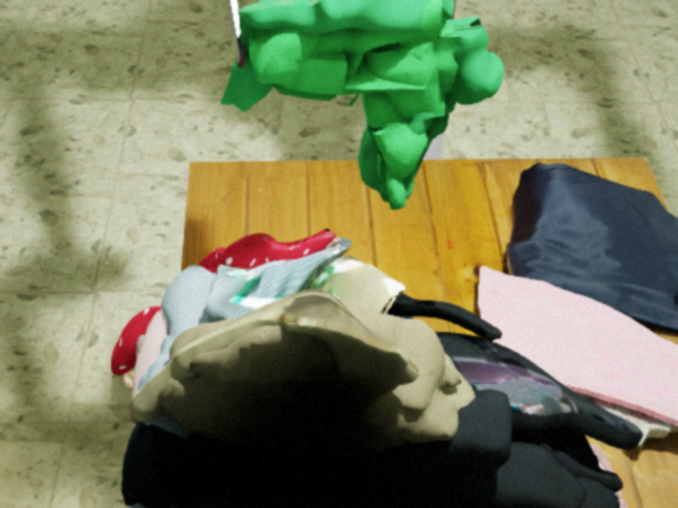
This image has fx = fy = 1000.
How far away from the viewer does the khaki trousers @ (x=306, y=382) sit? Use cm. roughly 88.6 cm
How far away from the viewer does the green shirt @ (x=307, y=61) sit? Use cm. roughly 89.5 cm
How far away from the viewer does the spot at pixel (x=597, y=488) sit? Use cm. roughly 108.8 cm
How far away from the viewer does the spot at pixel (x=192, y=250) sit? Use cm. roughly 153.6 cm
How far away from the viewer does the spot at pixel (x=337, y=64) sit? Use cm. roughly 89.7 cm
